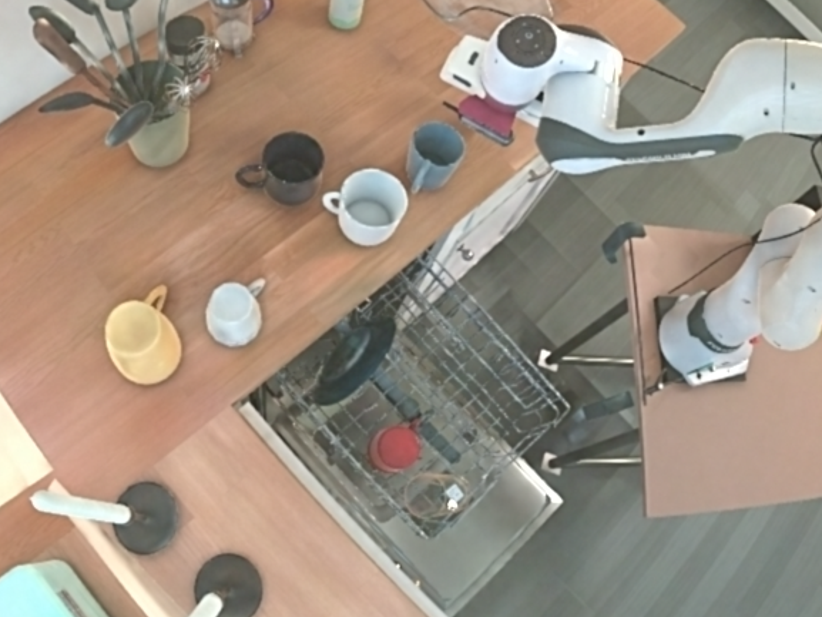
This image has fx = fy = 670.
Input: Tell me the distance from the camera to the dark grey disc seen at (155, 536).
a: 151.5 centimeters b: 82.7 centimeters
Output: b: 82.7 centimeters
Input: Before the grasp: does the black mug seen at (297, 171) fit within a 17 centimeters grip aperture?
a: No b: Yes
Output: b: Yes
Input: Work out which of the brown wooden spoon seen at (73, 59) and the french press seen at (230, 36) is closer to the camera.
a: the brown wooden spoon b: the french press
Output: a: the brown wooden spoon
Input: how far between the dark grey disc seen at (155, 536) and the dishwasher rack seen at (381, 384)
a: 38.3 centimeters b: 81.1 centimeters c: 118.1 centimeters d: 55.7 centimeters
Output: d: 55.7 centimeters
